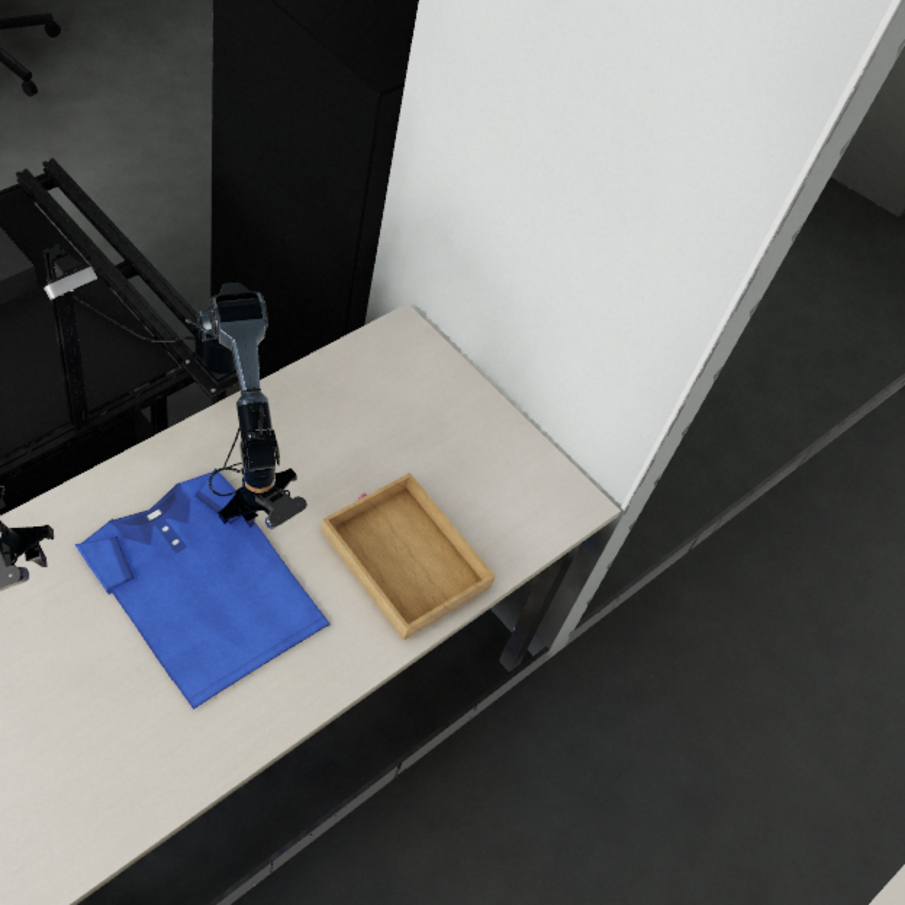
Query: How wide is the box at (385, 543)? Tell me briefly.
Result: 0.3 meters wide.
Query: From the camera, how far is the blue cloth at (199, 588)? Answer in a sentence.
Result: The depth is 2.1 meters.
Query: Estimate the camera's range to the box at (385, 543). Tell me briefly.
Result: Maybe 2.2 meters.
